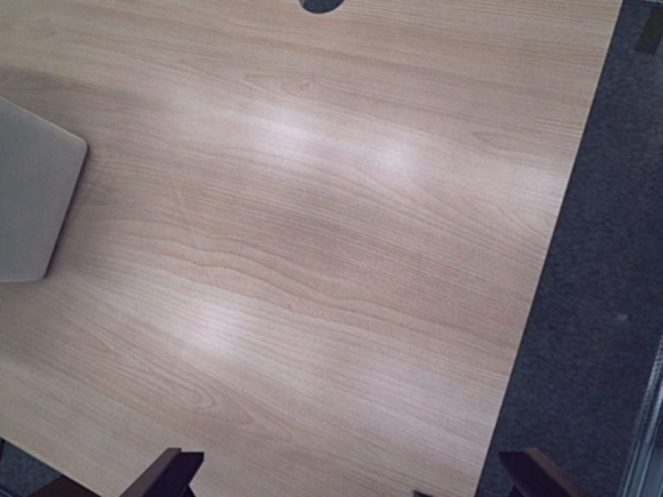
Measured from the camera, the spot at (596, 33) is ten inches away.
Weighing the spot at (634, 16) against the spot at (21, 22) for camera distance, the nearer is the spot at (21, 22).
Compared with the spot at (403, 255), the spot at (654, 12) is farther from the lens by twenty-three inches.
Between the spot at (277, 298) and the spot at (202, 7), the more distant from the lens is the spot at (202, 7).
